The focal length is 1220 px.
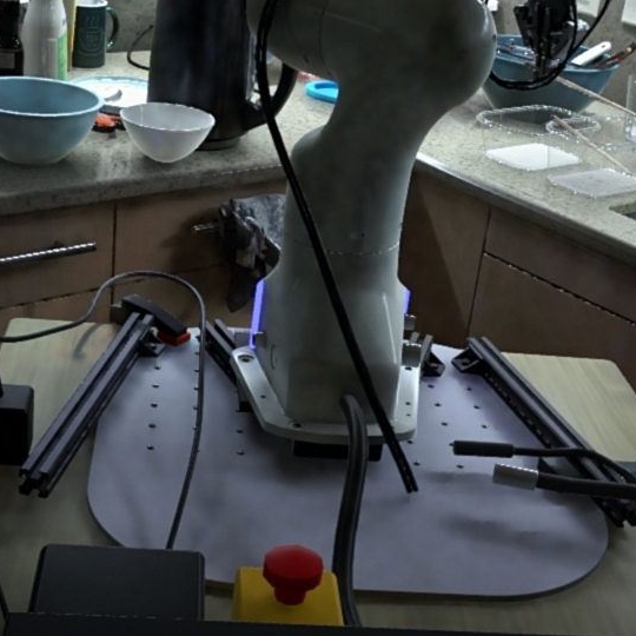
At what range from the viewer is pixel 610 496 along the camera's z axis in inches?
40.47

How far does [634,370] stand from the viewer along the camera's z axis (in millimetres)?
1652

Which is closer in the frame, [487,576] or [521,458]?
[487,576]

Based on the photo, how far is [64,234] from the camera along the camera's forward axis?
1599 mm

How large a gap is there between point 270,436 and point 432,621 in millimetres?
277

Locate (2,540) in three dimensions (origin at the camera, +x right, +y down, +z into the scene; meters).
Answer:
(-0.241, 0.170, 0.935)

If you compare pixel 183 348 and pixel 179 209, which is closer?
pixel 183 348

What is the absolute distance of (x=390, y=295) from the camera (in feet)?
3.69

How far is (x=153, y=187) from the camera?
1613 millimetres

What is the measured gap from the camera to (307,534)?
0.98 m

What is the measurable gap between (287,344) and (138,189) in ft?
1.92

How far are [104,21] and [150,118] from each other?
0.45 metres

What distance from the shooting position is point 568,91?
80.02 inches

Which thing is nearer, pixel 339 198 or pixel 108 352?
pixel 339 198

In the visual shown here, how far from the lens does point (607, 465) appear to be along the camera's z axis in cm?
108.8

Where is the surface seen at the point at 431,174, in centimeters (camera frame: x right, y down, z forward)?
(17.0, -21.5, 183.5)

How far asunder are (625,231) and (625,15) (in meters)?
0.75
